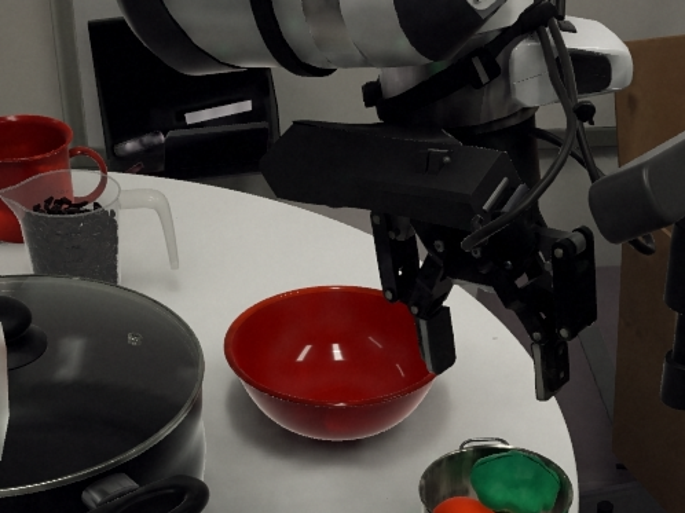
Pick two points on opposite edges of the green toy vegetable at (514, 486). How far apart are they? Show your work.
Actual size ~ 4.4 cm
Edge pixels: (488, 508), (544, 463)
Apparent size = sqrt((544 - 488)**2 + (508 - 463)**2) = 72 px
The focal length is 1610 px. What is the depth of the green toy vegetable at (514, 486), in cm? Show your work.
Depth = focal length * actual size / apparent size = 1610 * 4.4 / 72 = 98.4 cm
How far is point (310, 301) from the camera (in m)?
1.190
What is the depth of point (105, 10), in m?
1.777
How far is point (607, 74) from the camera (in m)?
0.824
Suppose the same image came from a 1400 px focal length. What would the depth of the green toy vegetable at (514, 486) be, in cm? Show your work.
Depth = focal length * actual size / apparent size = 1400 * 4.4 / 72 = 85.6 cm
